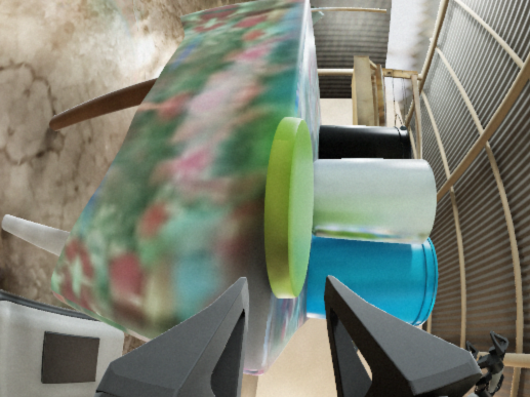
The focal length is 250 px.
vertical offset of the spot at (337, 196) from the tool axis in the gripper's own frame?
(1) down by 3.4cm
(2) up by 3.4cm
1
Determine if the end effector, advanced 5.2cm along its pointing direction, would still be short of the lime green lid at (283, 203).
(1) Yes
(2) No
2
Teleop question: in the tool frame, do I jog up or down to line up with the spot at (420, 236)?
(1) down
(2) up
1
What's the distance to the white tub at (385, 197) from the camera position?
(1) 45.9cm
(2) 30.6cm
2
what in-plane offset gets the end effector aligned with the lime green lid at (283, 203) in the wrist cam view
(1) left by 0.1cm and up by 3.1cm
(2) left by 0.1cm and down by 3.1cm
1
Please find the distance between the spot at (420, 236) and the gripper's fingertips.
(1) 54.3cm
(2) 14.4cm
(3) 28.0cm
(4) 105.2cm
3
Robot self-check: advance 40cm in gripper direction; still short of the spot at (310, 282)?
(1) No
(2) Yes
1
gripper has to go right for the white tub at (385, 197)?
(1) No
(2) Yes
2
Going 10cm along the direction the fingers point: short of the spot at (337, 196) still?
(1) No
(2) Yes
2
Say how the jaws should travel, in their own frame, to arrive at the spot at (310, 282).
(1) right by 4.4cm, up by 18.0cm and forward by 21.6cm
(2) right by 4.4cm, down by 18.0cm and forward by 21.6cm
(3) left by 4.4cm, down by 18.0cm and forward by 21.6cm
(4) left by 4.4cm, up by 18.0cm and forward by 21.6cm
2
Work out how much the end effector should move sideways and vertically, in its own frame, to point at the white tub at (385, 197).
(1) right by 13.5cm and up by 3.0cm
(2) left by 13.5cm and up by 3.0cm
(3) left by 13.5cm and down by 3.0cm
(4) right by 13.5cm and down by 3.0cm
4
